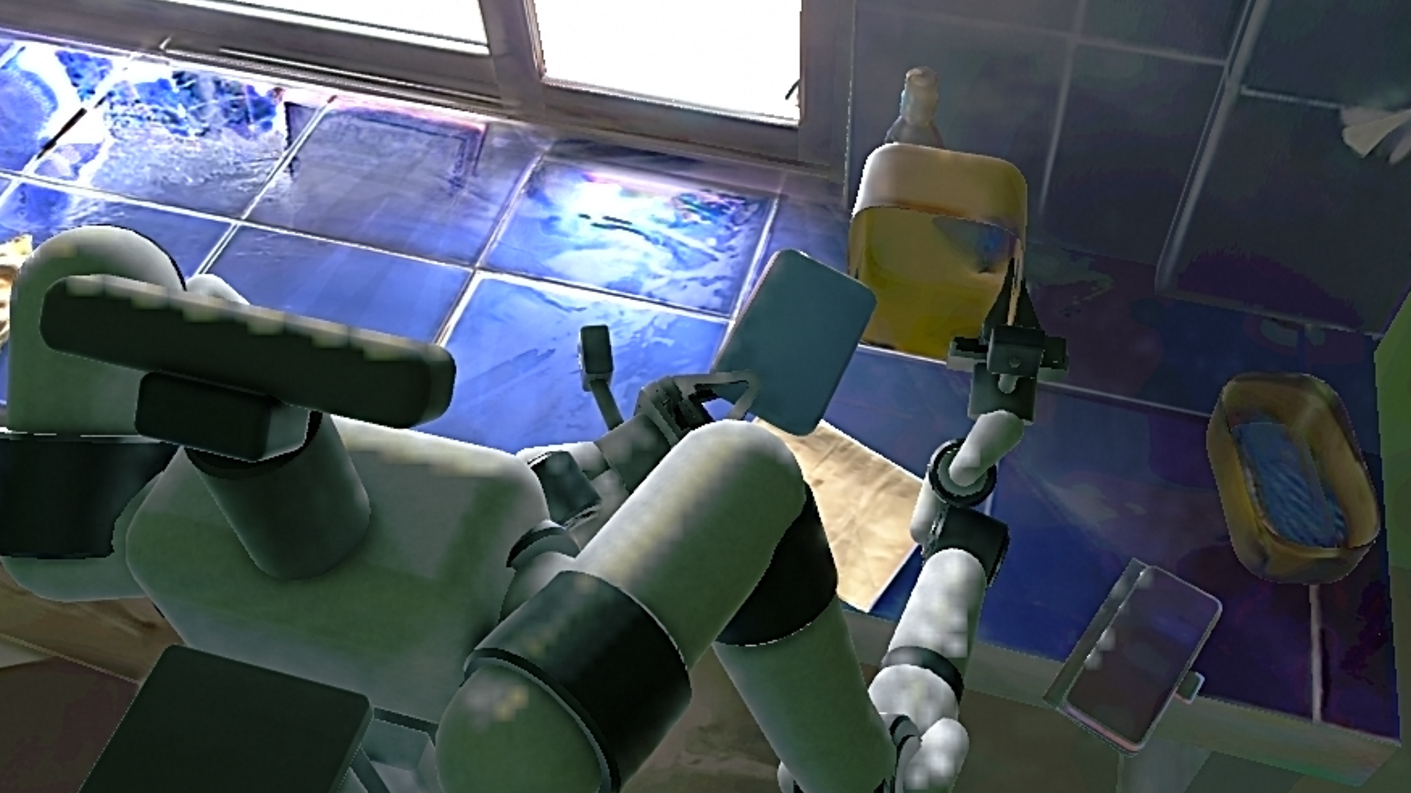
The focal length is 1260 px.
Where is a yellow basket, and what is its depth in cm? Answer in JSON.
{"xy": [1242, 392], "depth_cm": 122.4}
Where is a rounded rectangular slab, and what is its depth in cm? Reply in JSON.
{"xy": [1090, 692], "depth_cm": 106.3}
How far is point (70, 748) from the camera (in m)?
1.807
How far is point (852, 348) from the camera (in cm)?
103.9
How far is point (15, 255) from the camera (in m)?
1.422
